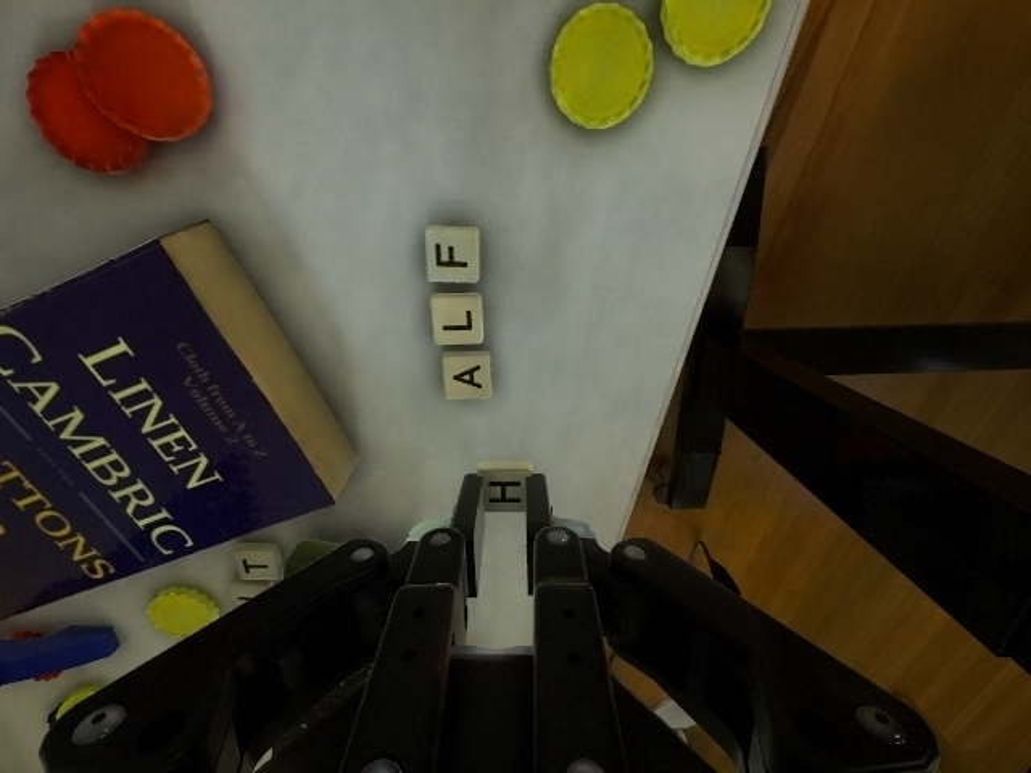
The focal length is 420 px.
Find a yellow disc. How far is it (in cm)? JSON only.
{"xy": [592, 89], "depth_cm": 13.3}
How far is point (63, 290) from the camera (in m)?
0.129
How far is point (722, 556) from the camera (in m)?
1.030
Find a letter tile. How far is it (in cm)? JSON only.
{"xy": [469, 369], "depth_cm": 16.7}
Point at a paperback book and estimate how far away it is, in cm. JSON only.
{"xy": [178, 456], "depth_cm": 15.2}
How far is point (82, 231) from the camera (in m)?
0.149
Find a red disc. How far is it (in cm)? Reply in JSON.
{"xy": [173, 76], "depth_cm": 12.7}
